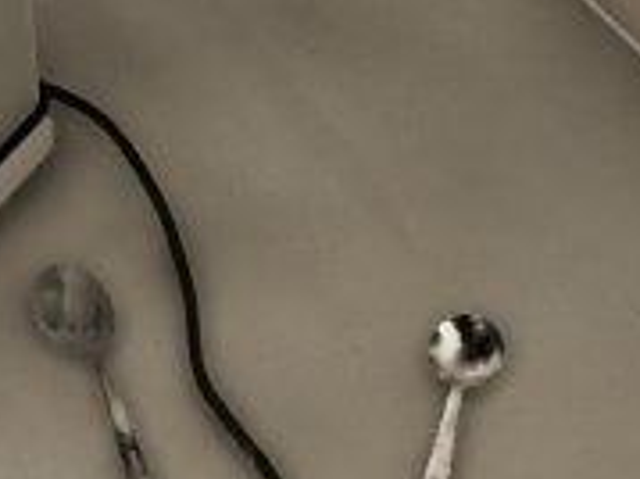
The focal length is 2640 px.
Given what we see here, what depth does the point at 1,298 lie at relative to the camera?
130.2 centimetres

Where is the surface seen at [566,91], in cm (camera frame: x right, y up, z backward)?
(13.0, 7.8, -141.0)

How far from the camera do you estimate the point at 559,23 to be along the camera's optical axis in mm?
1448

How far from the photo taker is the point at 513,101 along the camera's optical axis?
4.608ft

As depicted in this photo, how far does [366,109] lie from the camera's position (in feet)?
4.592

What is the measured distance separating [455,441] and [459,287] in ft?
0.325

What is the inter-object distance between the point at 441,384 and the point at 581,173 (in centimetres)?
16.3

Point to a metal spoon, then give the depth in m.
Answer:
(459, 348), 1.278 m

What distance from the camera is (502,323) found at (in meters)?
1.294

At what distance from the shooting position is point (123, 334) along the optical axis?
1286 mm

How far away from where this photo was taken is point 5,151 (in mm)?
1319

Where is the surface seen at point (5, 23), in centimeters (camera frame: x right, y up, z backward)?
(-15.2, 10.5, -127.9)

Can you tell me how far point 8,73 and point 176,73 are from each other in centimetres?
14.0

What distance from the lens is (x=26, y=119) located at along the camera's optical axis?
1335mm
